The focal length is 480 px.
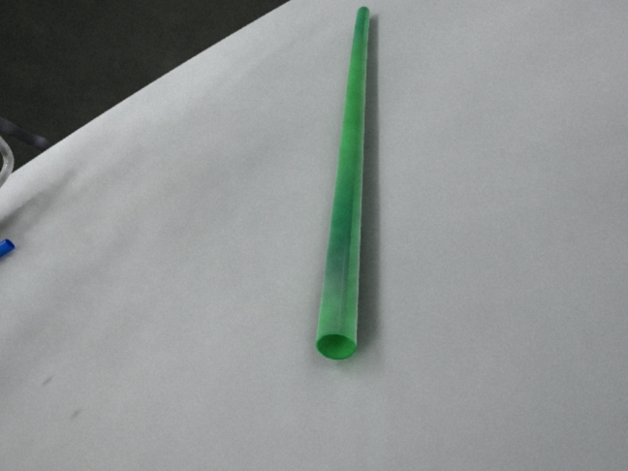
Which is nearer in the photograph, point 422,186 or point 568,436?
point 568,436

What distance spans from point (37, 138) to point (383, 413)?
920mm

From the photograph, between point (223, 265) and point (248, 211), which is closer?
point (223, 265)

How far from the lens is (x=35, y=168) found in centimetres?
51.6

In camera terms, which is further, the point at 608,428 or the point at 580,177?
the point at 580,177

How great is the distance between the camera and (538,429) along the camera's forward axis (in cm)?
6.5

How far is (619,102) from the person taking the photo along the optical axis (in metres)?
0.111

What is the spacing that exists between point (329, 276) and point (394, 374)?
0.026 metres

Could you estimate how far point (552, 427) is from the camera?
0.064 metres

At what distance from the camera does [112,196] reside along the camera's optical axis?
0.268 m

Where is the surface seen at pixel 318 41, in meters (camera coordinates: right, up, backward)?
(0.003, 0.126, -0.315)

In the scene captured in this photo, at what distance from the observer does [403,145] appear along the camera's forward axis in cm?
14.6

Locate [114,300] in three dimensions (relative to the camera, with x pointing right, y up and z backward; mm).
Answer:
(-67, -22, -162)

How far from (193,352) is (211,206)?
0.078 m

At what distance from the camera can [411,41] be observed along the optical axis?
0.220 meters

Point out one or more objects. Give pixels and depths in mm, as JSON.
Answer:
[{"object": "green stick", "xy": [336, 322], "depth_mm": 90}]

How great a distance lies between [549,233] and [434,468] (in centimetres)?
4.9

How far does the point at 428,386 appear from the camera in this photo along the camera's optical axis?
0.078m
